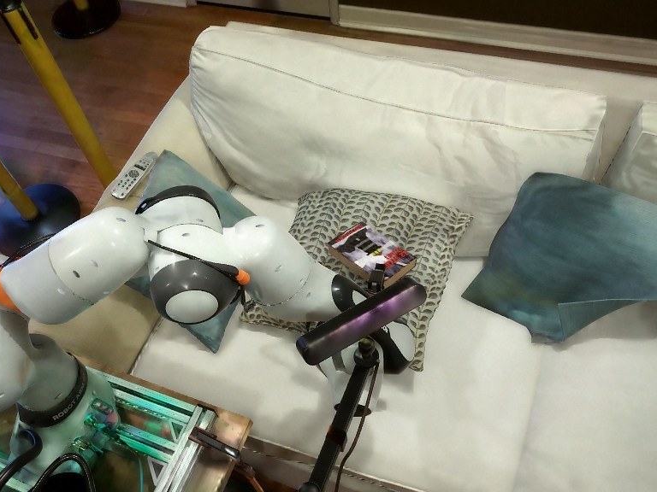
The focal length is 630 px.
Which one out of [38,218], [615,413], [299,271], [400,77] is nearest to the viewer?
[299,271]

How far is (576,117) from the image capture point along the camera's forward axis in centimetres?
137.4

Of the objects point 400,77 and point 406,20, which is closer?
point 400,77

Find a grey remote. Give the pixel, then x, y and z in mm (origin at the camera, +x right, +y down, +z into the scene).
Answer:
(128,182), at (-521, -166, 1619)

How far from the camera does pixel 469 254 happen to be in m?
1.64

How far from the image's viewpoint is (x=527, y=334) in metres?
1.53

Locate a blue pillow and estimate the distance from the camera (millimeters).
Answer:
(558, 260), 1420 millimeters

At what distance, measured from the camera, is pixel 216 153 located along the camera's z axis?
5.813 feet

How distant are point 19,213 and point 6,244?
14.4cm

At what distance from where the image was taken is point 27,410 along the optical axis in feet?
3.41

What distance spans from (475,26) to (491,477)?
6.715 ft

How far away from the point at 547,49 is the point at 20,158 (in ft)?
7.62

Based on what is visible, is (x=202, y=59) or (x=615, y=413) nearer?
(x=615, y=413)

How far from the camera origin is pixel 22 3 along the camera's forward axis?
154.5cm

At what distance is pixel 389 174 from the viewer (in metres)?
1.62

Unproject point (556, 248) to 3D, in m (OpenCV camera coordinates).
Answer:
(0.499, 0.005, 1.410)

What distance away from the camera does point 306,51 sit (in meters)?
1.59

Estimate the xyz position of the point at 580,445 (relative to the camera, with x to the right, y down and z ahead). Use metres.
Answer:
(0.533, 0.423, 1.367)

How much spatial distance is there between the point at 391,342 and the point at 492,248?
582 mm
